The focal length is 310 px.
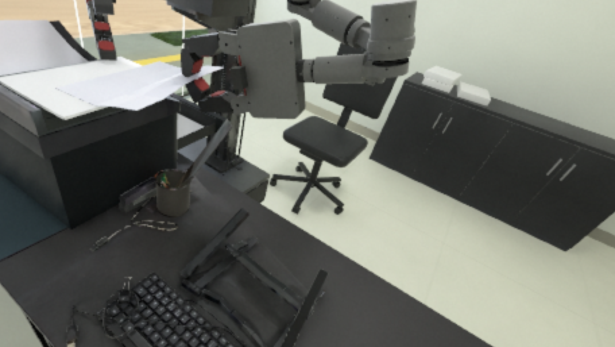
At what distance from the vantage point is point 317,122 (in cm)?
218.3

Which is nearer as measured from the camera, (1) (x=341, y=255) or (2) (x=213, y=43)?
(2) (x=213, y=43)

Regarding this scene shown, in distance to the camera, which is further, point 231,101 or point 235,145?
point 235,145

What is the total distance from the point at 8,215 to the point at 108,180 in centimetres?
24.5

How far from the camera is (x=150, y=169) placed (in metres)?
0.829

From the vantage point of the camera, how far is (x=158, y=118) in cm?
78.1

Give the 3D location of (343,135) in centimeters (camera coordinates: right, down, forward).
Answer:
(21.5, -24.2, 210.5)

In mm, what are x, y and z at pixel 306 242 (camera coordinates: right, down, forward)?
(-8, 192, 853)

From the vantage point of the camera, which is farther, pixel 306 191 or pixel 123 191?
pixel 306 191

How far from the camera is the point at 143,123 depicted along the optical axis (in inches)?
29.21

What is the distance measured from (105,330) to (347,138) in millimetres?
1765

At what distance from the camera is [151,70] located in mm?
755

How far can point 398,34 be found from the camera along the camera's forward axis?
51.1cm

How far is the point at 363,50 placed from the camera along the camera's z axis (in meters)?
0.835

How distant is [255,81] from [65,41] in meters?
0.596

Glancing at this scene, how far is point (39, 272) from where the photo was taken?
0.562m

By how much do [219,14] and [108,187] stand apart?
0.643 metres
